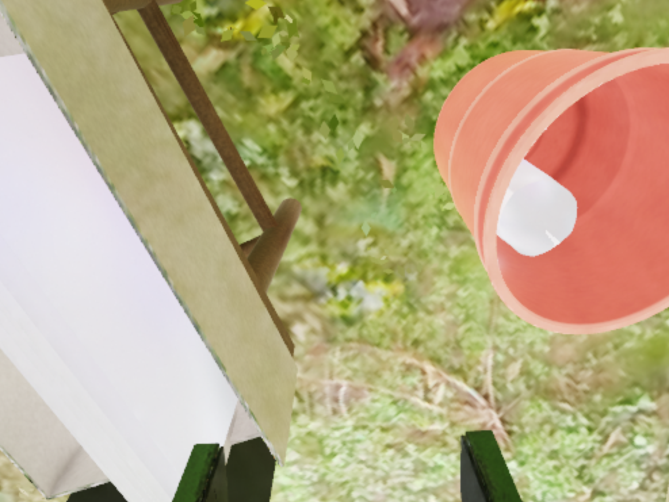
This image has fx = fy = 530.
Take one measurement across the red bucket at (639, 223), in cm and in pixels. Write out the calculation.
Physical size ≈ 27.7 cm
Opposite edges: (603, 53), (608, 331)
Size in the image = sqrt((608 - 603)^2 + (331 - 53)^2) = 278 px
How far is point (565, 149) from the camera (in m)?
0.722
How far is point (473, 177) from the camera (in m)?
0.524
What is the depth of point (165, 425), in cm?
21.3
